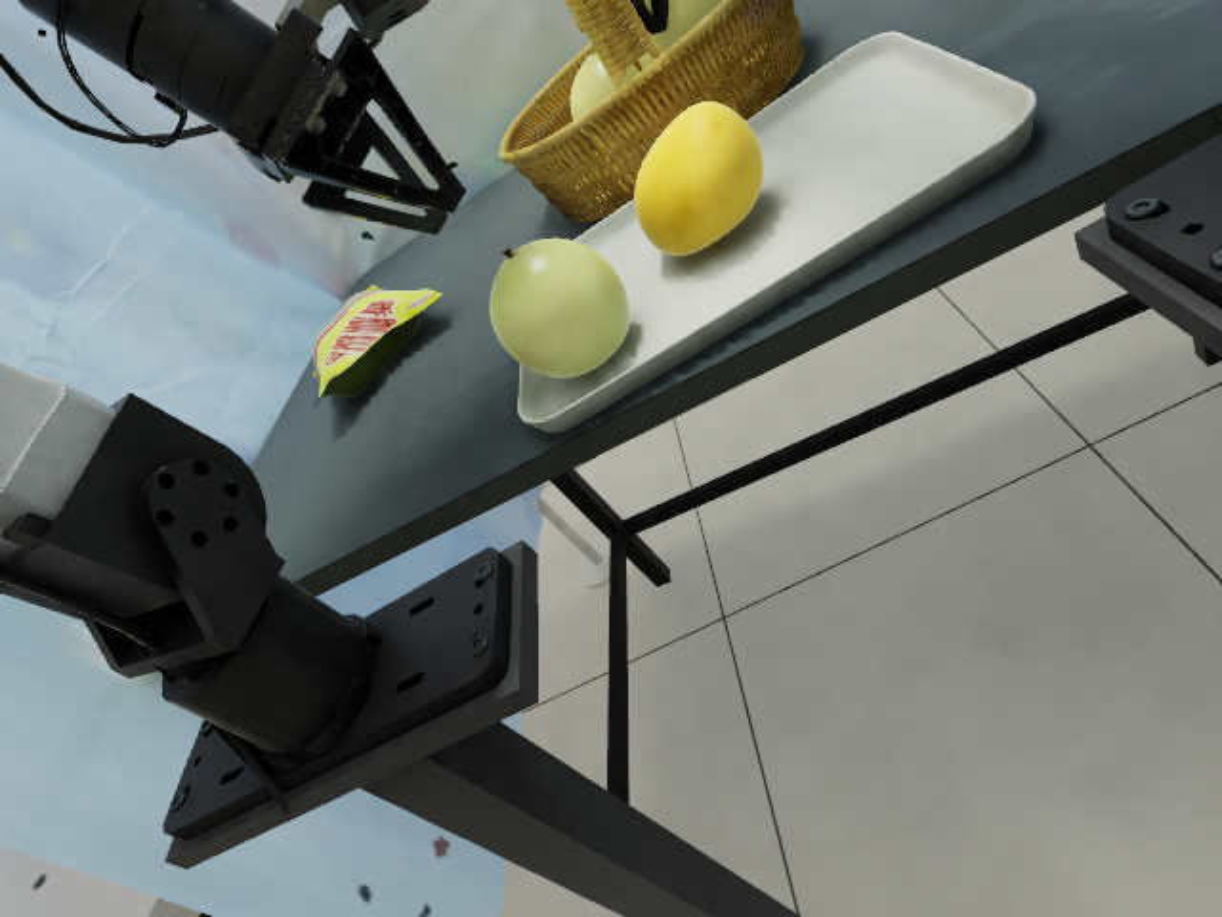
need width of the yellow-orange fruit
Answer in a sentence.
I'd put it at 8.4 cm.

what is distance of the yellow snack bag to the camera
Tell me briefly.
65.2 cm.

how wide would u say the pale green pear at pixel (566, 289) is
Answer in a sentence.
I'd put it at 7.8 cm.

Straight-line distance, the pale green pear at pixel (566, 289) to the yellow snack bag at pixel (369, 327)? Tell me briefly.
About 32.9 cm, straight-line.

